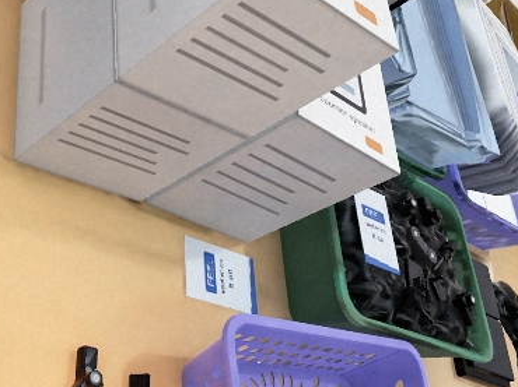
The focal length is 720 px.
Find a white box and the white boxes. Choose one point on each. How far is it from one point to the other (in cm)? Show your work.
White box: at (298, 20), depth ~ 36.7 cm
White boxes: at (115, 130), depth ~ 45.3 cm
Offset across the image ~ 11.1 cm
Depth offset = 45.3 - 36.7 = 8.6 cm
Distance = sqrt(offset across the image**2 + depth offset**2) = sqrt(11.1**2 + 8.6**2) = 14.0 cm
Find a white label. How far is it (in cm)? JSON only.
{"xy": [374, 210], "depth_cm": 64.6}
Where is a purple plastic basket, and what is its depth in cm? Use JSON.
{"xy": [224, 375], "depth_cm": 46.2}
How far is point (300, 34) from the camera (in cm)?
37.7
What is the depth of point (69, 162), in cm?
48.6
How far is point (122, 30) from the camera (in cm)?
41.5
